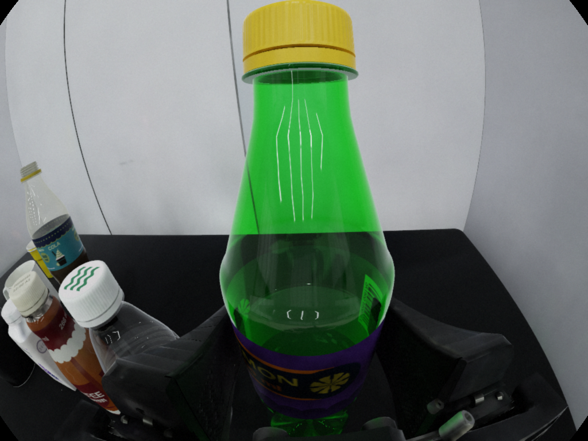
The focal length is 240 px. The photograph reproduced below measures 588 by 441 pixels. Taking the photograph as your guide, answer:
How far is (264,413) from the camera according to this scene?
0.17 meters

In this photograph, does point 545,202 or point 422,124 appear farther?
point 422,124

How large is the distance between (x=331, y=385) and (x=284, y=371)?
0.02 metres

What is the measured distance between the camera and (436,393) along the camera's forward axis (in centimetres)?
4.5

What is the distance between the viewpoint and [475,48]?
0.24 meters

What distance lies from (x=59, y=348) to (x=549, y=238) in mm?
504

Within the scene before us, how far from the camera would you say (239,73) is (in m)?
0.32

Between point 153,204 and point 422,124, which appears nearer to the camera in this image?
point 422,124

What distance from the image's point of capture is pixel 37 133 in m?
0.37

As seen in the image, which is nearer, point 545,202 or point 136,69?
point 545,202

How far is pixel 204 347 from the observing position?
0.210 feet

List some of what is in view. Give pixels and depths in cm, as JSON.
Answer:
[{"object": "green soda bottle", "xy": [313, 228], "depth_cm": 5.5}, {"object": "cola bottle", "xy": [63, 242], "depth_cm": 19.0}]

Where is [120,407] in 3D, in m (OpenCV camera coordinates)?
(-0.049, 0.052, 0.041)

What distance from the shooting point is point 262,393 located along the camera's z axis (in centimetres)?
8.9

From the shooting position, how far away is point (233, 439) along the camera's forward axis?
14.7cm

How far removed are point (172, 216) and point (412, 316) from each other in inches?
18.87

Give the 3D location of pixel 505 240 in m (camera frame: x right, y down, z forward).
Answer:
(0.323, 0.030, 0.272)

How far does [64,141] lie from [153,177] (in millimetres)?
307
